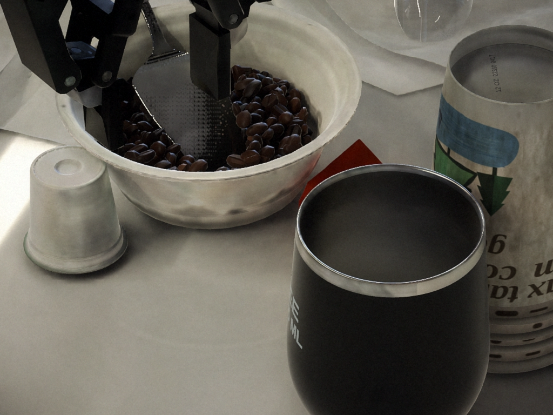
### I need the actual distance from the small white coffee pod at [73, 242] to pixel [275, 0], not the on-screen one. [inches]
9.9 inches

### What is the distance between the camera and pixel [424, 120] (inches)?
42.6 inches

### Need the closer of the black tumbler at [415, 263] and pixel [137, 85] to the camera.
The black tumbler at [415, 263]

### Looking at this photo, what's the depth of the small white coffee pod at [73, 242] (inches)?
38.4 inches

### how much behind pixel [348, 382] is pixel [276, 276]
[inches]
5.7 inches

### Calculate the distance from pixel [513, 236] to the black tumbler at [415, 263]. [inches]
1.8 inches

